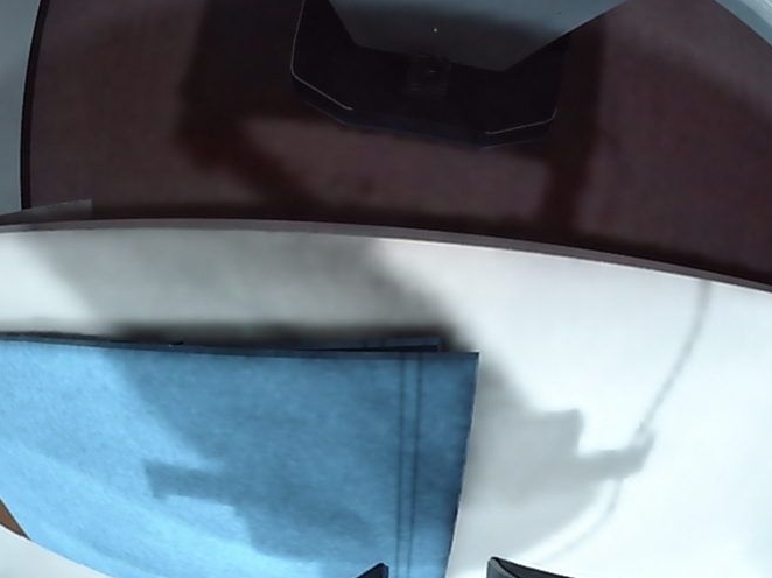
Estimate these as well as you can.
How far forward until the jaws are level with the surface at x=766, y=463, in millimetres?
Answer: 19 mm or so.
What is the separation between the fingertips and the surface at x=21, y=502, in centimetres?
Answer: 23 cm.
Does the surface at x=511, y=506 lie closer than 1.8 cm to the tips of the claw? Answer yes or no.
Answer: no
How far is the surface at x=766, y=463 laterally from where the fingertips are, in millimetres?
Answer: Close to 188 mm to the right.
